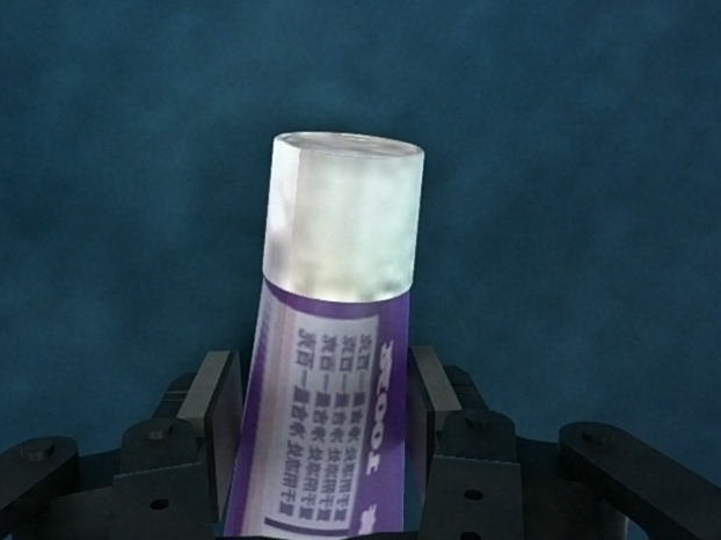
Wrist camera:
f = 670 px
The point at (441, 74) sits 16.3 cm from the camera.
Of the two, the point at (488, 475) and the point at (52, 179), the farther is the point at (52, 179).
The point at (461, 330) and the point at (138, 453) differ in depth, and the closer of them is the point at (138, 453).
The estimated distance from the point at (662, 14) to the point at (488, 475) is 12.6 cm.
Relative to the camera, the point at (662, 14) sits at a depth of 16.2 cm.
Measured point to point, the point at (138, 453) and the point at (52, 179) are 8.8 cm apart.
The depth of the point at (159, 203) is 16.6 cm.
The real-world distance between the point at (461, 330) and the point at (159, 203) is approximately 8.5 cm.
